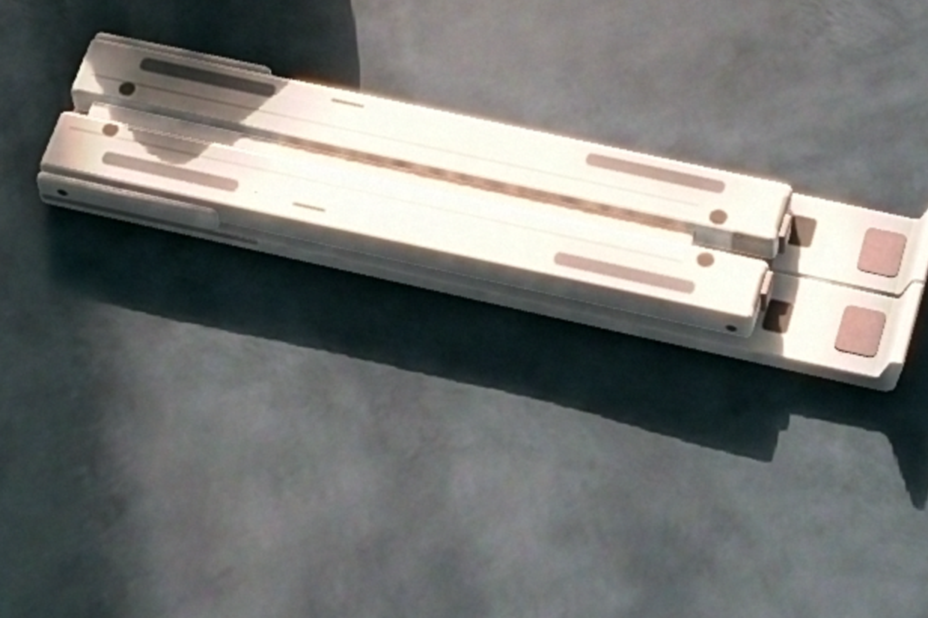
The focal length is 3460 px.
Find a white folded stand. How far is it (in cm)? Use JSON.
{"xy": [606, 219], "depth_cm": 106.0}
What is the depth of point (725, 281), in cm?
104.2
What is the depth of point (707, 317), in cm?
103.9
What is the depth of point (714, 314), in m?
1.037
